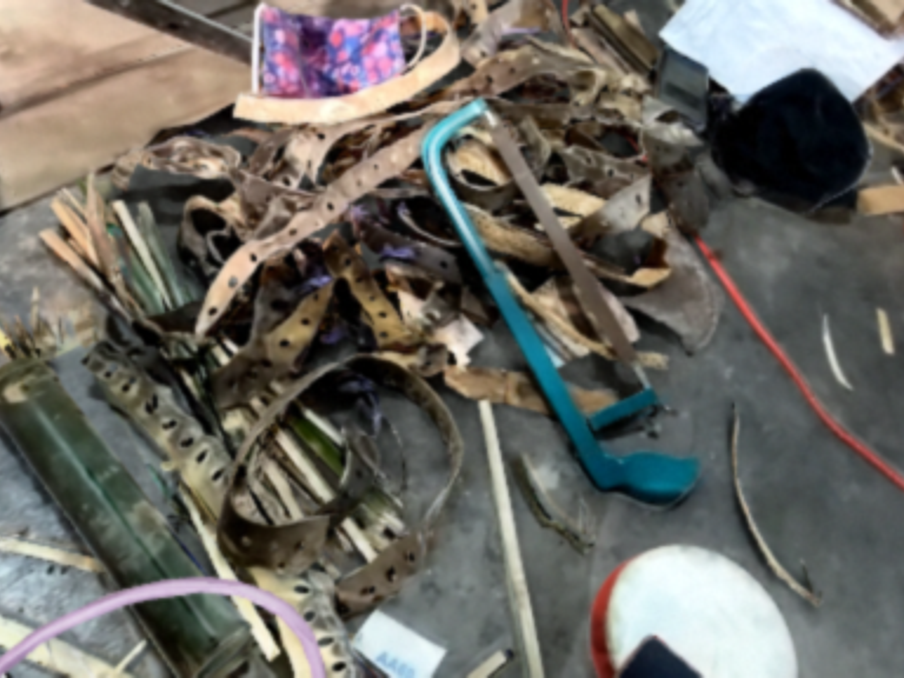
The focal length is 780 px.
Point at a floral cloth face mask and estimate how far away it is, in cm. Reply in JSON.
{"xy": [366, 43], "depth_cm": 83.3}
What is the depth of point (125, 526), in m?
0.592
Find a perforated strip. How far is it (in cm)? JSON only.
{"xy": [177, 436], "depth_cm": 67.5}
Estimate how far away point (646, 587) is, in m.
0.673
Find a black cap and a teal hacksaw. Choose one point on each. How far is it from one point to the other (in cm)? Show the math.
Black cap: pixel (811, 128), depth ≈ 102.7 cm
Teal hacksaw: pixel (662, 474), depth ≈ 77.8 cm
Gap in the image plane ≈ 49.2 cm
Depth gap = 102.7 - 77.8 = 24.9 cm
Straight-line distance = √(gap in the image plane² + depth gap²) = √(49.2² + 24.9²) = 55.1 cm
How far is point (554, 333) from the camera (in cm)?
86.6
